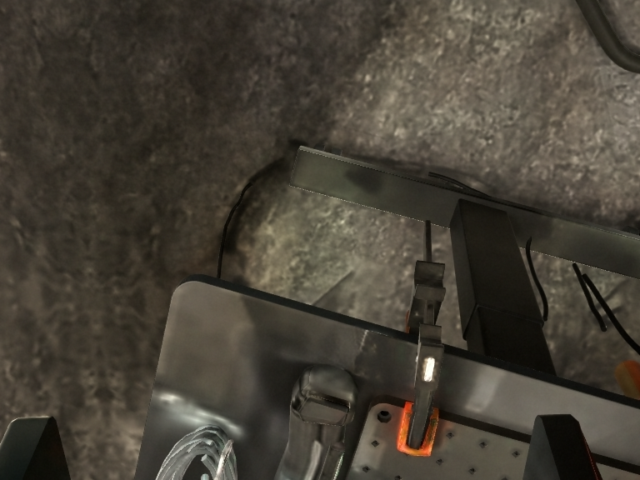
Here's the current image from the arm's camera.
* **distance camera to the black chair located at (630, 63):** 115.3 centimetres
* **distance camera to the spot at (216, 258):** 138.8 centimetres
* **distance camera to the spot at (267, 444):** 61.5 centimetres
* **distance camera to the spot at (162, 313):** 144.4 centimetres
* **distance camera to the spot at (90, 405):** 154.3 centimetres
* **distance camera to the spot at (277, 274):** 138.6 centimetres
